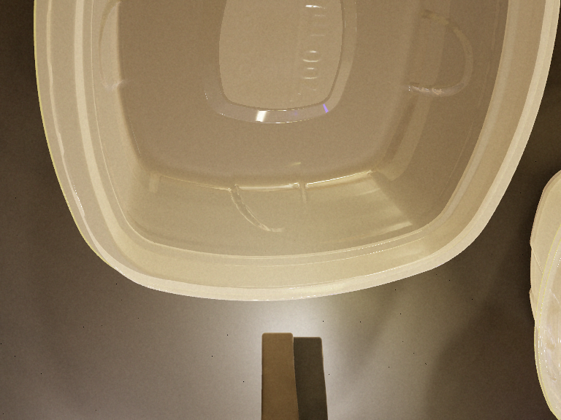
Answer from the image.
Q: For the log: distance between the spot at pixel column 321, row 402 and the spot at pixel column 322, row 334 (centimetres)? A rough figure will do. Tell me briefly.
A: About 21 centimetres, straight-line.
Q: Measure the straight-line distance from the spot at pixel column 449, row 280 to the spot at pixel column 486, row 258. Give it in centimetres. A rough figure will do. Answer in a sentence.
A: It's about 2 centimetres.
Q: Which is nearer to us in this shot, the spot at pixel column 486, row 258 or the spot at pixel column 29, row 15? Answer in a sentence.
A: It's the spot at pixel column 29, row 15.
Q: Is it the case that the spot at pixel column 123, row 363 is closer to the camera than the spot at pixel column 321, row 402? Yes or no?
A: no
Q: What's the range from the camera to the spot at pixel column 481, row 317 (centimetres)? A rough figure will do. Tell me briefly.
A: Around 36 centimetres.
